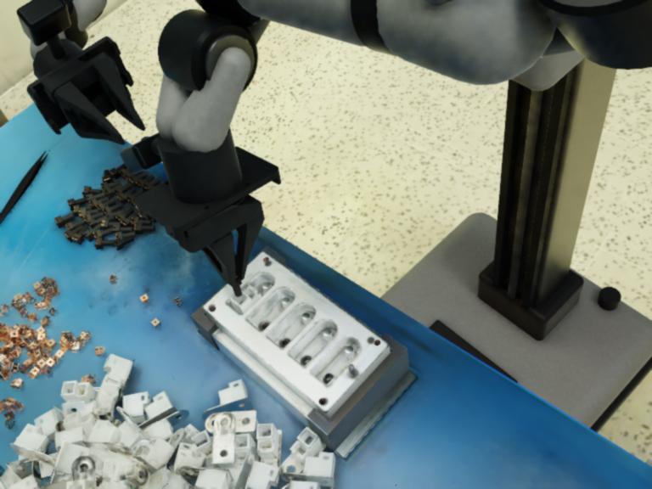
> i need the depth for the loose white housing at pixel (266, 456)
Report lengths in centimetres. Format: JSON
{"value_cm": 62.2}
> How far is the spot at pixel (376, 441) away from the loose white housing at pixel (266, 456)? Report lengths in centimetres. Format: JSON
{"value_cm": 9.7}
> Looking at this photo, what's the depth of the spot at pixel (80, 279)? Report lengths in centimetres. Format: JSON
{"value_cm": 77.5}
> Give me the range from the camera to the spot at pixel (305, 160). Report lengths in centimetres. Format: JSON
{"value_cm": 201.7}
